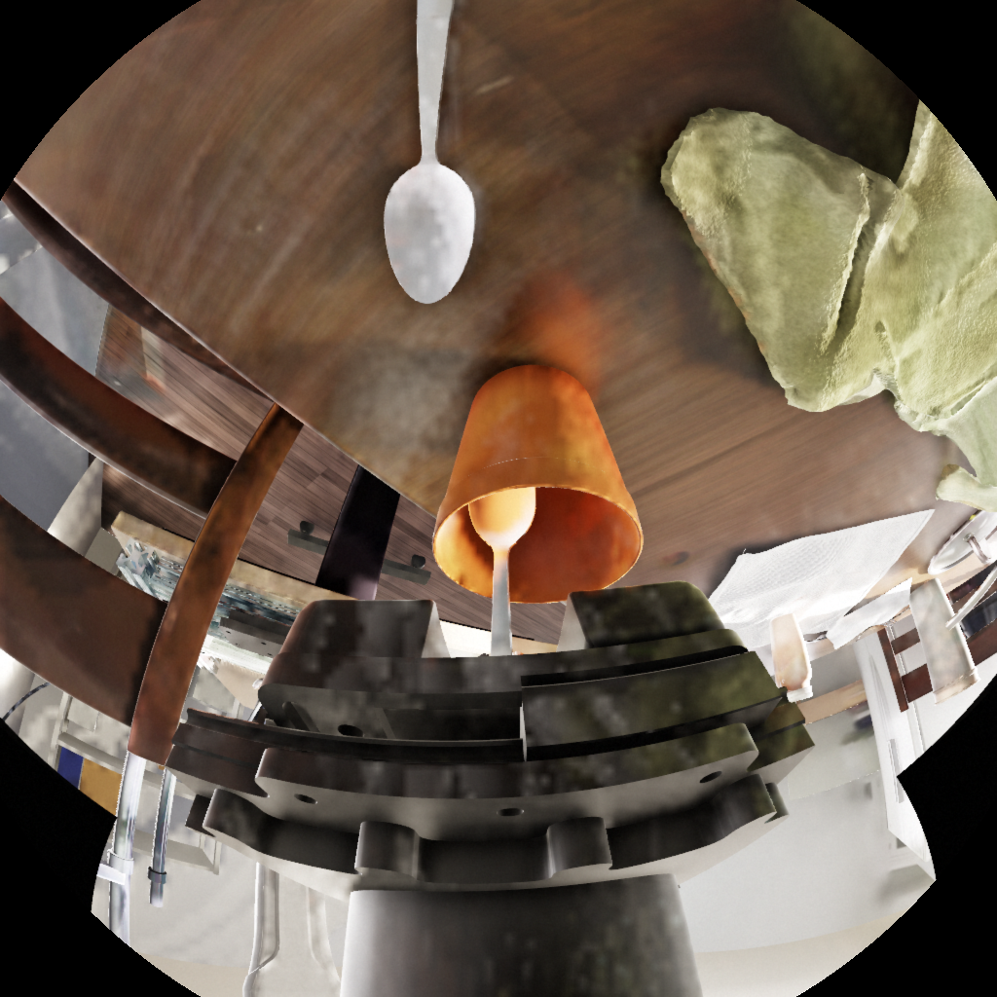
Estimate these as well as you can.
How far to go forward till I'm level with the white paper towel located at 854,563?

About 10.2cm.

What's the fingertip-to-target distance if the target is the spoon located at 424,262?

About 16.1cm.

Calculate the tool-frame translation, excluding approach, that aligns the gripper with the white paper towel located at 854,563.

35.5cm to the right; 5.4cm down.

